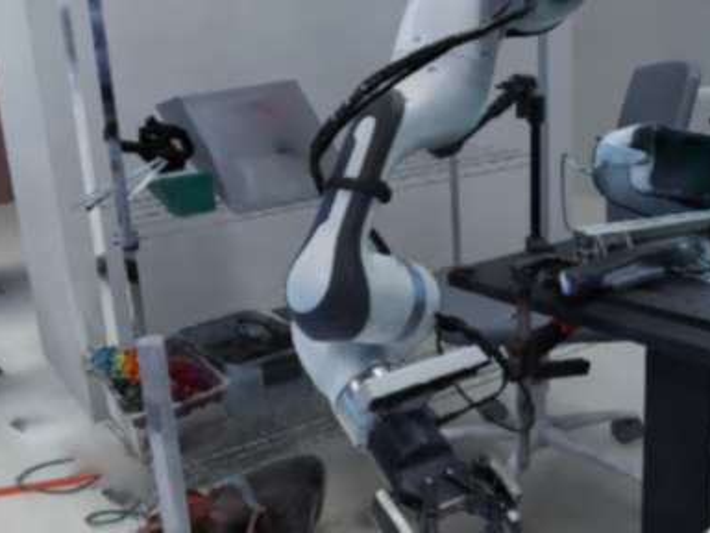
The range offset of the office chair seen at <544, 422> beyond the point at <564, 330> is 100 centimeters.
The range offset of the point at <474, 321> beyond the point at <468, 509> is 90 centimeters.
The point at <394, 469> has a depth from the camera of 81 centimeters.
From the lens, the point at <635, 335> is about 83 centimeters away.
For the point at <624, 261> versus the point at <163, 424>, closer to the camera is the point at <163, 424>.
